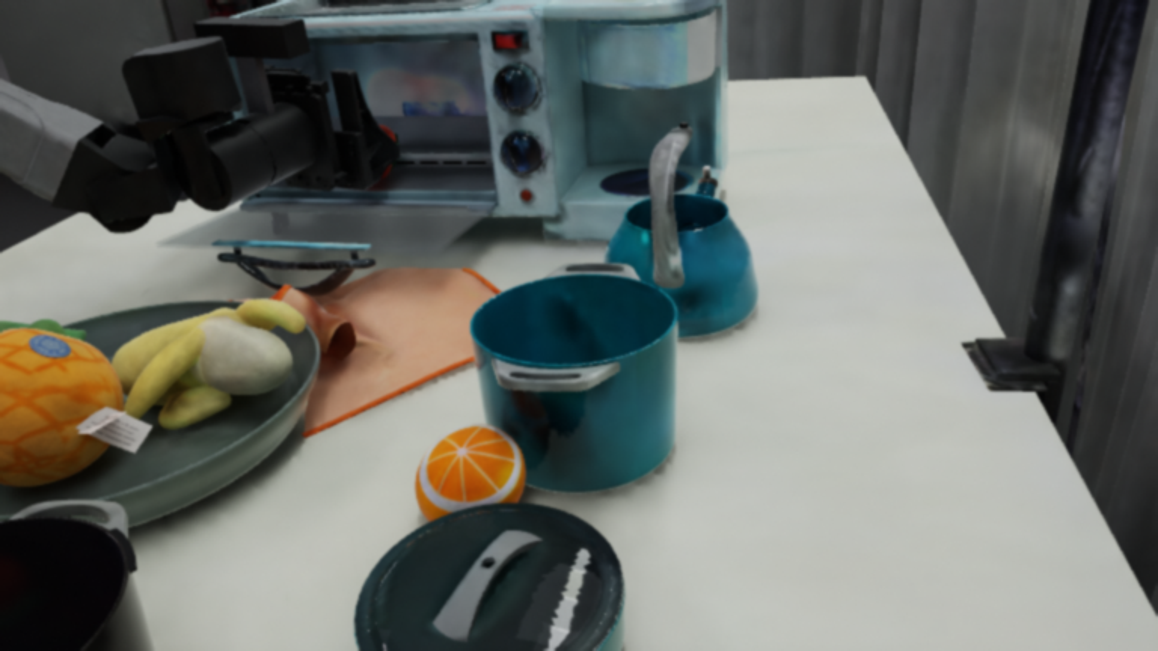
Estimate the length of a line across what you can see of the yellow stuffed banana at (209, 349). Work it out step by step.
Actual span ≈ 5.9 cm
Opposite edges: (198, 316), (228, 406)
Span in pixels = √((228 − 198)² + (406 − 316)²) = 95 px
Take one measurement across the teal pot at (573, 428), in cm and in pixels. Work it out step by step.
Actual span ≈ 10.6 cm
Opposite edges: (478, 378), (677, 378)
Span in pixels = 677 − 478 = 199 px
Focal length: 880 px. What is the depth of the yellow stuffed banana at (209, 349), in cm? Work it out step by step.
Depth = focal length × actual span ÷ span in pixels = 880 × 5.9 ÷ 95 = 54.7 cm
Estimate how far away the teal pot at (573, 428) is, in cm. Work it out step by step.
Depth = focal length × actual span ÷ span in pixels = 880 × 10.6 ÷ 199 = 46.9 cm
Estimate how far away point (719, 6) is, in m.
0.758
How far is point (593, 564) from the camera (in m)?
0.374
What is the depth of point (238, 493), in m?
0.497
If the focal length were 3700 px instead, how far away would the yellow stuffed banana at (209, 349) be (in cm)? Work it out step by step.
Depth = focal length × actual span ÷ span in pixels = 3700 × 5.9 ÷ 95 = 229.8 cm
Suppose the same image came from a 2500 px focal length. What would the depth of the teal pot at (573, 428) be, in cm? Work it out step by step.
Depth = focal length × actual span ÷ span in pixels = 2500 × 10.6 ÷ 199 = 133.2 cm
